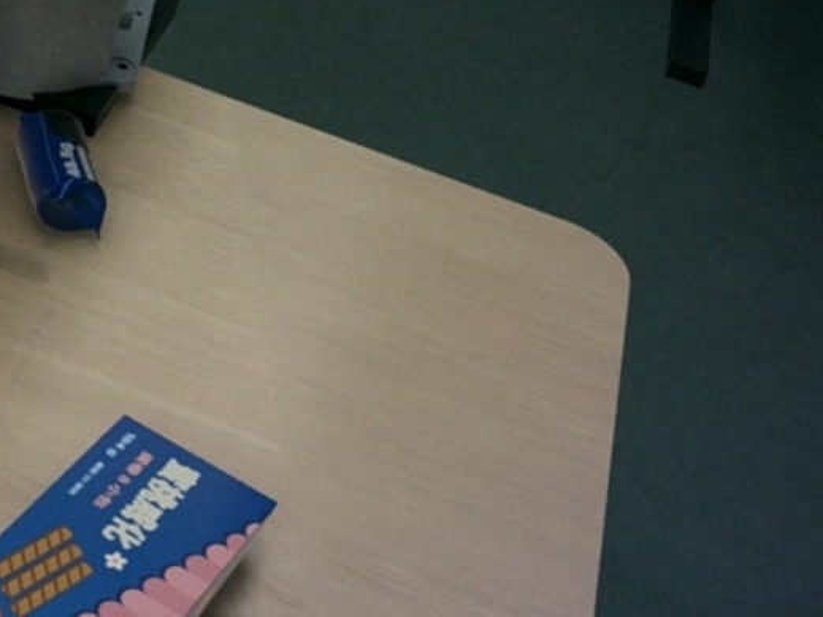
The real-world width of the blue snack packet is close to 4.6 cm.
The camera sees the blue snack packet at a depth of 102.9 cm.
